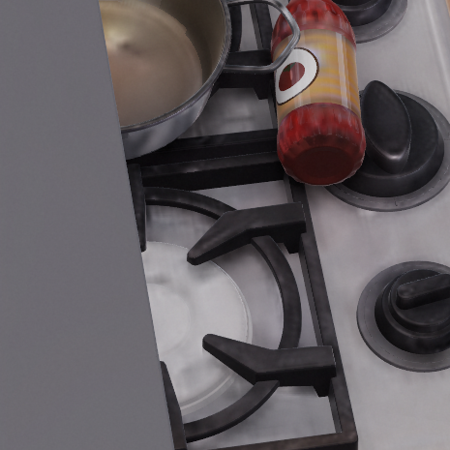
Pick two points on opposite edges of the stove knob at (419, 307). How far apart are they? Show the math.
Real size ≈ 3.3 cm
Edge pixels: (402, 273), (441, 351)
Size in pixels = sqrt((441 - 402)^2 + (351 - 273)^2) = 87 px
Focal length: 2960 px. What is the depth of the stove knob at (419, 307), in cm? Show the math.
Depth = focal length * real size / size in pixels = 2960 * 3.3 / 87 = 112.3 cm
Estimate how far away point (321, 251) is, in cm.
113.9
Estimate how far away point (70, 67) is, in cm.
54.3
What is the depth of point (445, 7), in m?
1.225
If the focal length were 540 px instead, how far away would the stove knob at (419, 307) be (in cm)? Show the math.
Depth = focal length * real size / size in pixels = 540 * 3.3 / 87 = 20.5 cm
